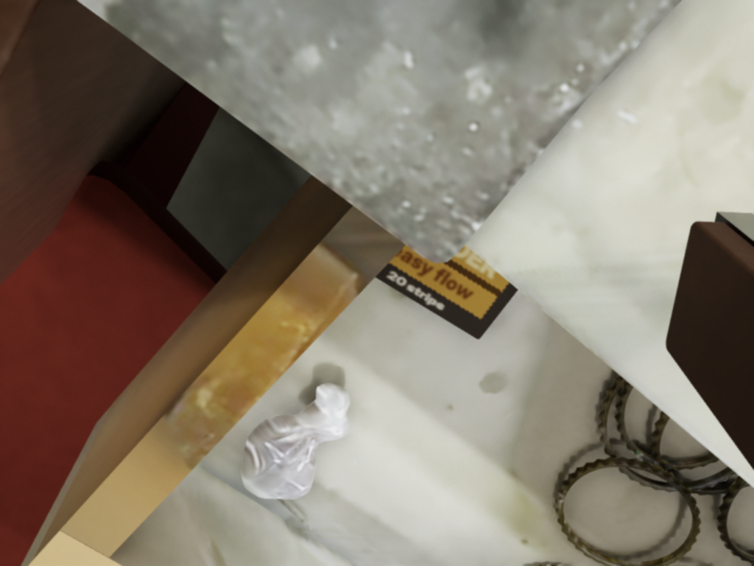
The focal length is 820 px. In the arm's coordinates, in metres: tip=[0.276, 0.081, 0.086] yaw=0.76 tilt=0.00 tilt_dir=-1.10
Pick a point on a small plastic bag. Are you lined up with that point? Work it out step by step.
Small plastic bag: pixel (280, 463)
Where the gripper would land: (342, 121)
Error right in the image ~ -0.022 m
Error up in the image ~ -0.179 m
Image right, in the arm's axes = (cos(yaw), sin(yaw)) = (cos(0.76), sin(0.76)) = (0.725, 0.689)
Image up, in the arm's axes = (-sin(yaw), cos(yaw)) = (-0.689, 0.725)
Move = error right * image right + error up * image up = -0.022 * (0.725, 0.689) + (-0.179) * (-0.689, 0.725) = (0.107, -0.145) m
Goal = tip + move = (0.276, 0.081) + (0.107, -0.145) = (0.383, -0.064) m
Distance to move = sqrt(0.107**2 + (-0.145)**2) = 0.180 m
Lined up (within 0.02 m)? 0.180 >= 0.02, so no
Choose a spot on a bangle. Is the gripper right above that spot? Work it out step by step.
Bangle: pixel (625, 396)
Where the gripper would land: (342, 121)
Error right in the image ~ 0.124 m
Error up in the image ~ -0.147 m
Image right, in the arm's axes = (cos(yaw), sin(yaw)) = (cos(0.76), sin(0.76)) = (0.725, 0.689)
Image up, in the arm's axes = (-sin(yaw), cos(yaw)) = (-0.689, 0.725)
Move = error right * image right + error up * image up = 0.124 * (0.725, 0.689) + (-0.147) * (-0.689, 0.725) = (0.191, -0.021) m
Goal = tip + move = (0.276, 0.081) + (0.191, -0.021) = (0.467, 0.060) m
Distance to move = sqrt(0.191**2 + (-0.021)**2) = 0.192 m
Lined up (within 0.02 m)? 0.192 >= 0.02, so no
